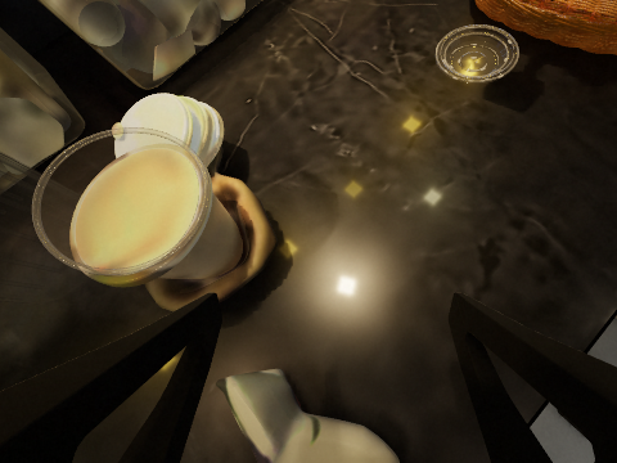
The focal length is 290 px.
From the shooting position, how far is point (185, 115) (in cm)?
25.3

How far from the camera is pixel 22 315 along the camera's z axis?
331 millimetres

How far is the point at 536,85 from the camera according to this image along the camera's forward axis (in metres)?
0.278

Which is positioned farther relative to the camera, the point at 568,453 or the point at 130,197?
the point at 568,453

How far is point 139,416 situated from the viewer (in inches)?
10.35

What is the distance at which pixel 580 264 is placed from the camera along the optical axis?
0.212 metres

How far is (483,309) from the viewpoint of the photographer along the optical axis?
8.6 centimetres

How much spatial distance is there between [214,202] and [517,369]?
20.4 centimetres

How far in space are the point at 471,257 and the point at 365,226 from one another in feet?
0.315

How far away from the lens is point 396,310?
9.36 inches

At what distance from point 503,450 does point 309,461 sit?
0.150 metres

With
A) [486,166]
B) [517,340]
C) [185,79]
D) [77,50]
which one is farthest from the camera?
[77,50]

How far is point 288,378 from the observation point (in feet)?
0.792

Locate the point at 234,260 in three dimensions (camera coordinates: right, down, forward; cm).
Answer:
(-6.3, 2.6, 27.1)

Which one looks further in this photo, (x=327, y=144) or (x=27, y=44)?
(x=27, y=44)

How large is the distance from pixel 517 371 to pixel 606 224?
25.1 cm

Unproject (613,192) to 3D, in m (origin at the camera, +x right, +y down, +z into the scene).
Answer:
(0.267, -0.034, 0.224)
